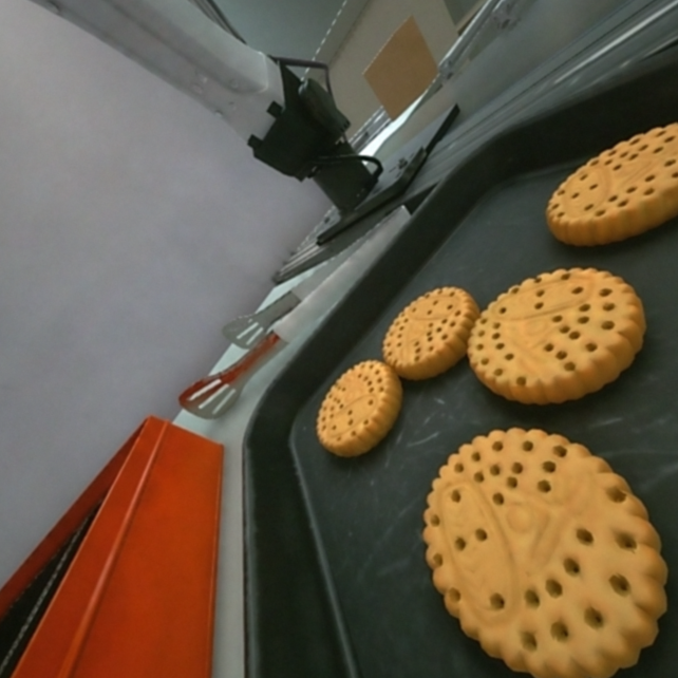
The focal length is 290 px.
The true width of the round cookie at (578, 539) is 0.045 metres.
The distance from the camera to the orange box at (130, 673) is 0.101 metres.
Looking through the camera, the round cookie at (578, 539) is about 0.057 metres away.
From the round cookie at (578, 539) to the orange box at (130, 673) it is 0.151 metres.
